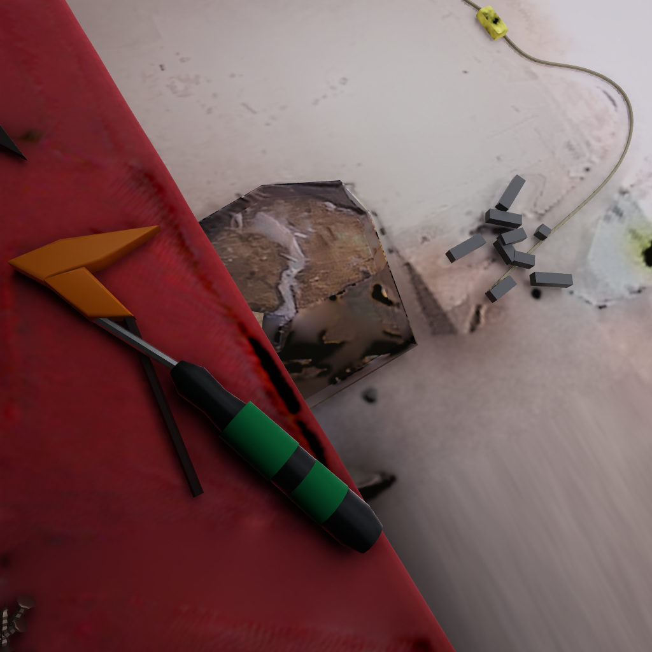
From the viewpoint of this photo, the point at (65, 256) is 26.6 centimeters away.
The estimated depth of the green black screwdriver at (287, 476) from the camera is 25.0 centimeters.
In this image, the depth of the point at (553, 285) is roughly 131.3 centimeters.
From the viewpoint of this photo, the point at (312, 488) is 25.0 centimeters away.
The depth at the point at (540, 277) is 129.4 centimeters.
The camera's distance to the point at (278, 441) comes out to 25.3 centimeters.
The camera's distance to the point at (326, 525) comes out to 25.2 centimeters.
